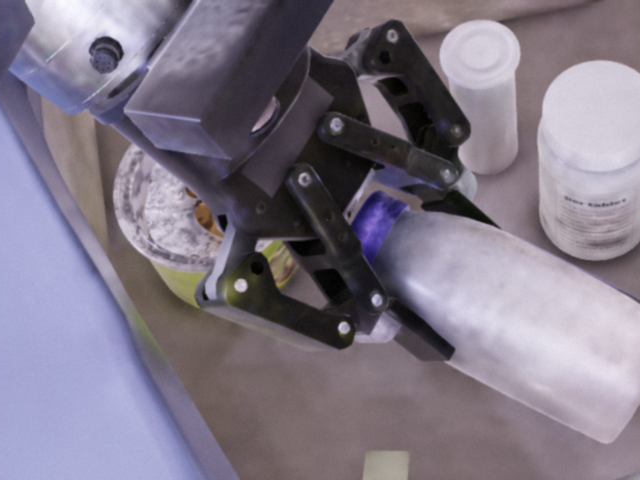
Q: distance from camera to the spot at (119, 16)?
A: approx. 20.9 inches
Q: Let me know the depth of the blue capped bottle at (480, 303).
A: approx. 23.7 inches
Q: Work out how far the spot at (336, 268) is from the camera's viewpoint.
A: approx. 23.7 inches
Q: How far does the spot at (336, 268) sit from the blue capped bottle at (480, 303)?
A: approx. 2.3 inches
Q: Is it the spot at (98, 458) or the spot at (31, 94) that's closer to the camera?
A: the spot at (98, 458)
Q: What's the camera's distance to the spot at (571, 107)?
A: approx. 25.6 inches
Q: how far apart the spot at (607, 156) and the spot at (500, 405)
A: approx. 5.1 inches
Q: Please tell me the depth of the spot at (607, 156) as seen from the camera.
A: approx. 25.1 inches
